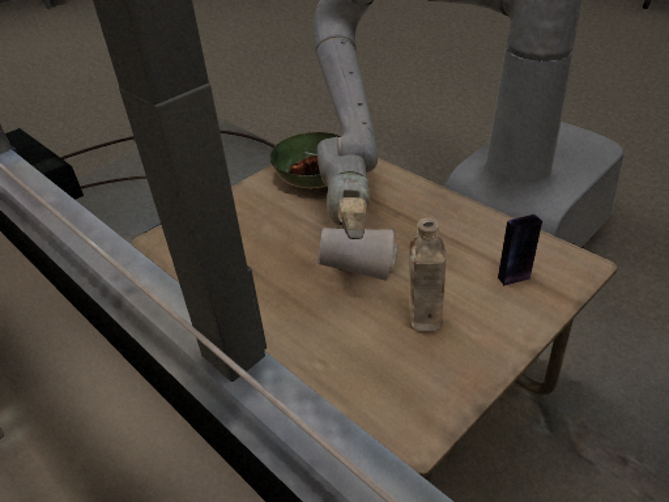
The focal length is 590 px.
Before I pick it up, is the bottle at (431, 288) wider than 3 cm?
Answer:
Yes
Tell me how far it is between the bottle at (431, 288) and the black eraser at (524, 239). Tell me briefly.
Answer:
About 21.3 cm.
